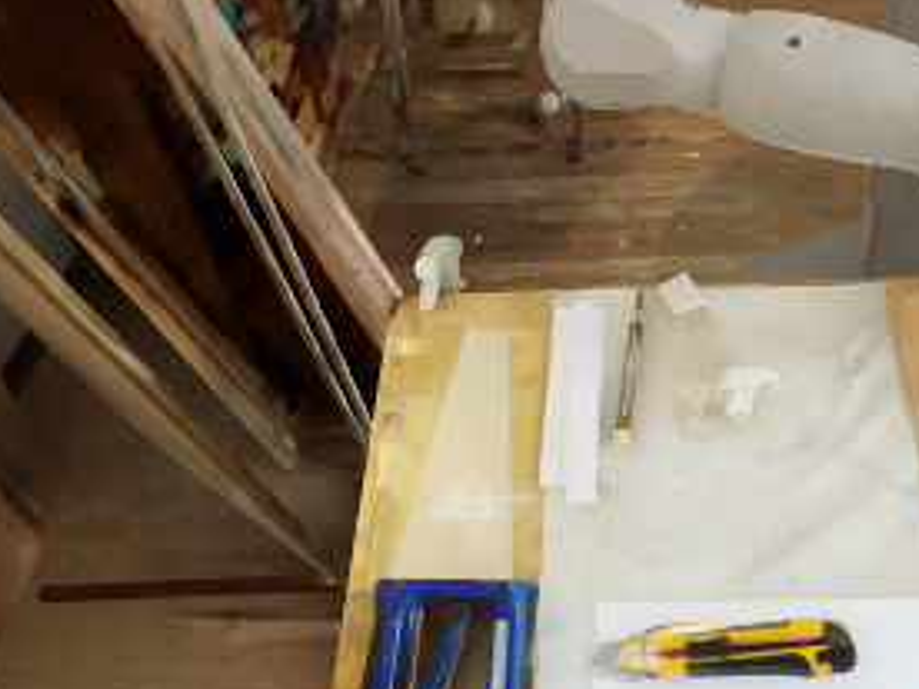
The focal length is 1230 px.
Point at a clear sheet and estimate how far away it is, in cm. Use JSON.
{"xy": [454, 397], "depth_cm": 108.9}
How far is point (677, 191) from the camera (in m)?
2.577
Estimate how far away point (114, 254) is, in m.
1.772
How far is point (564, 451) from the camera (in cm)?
104.1
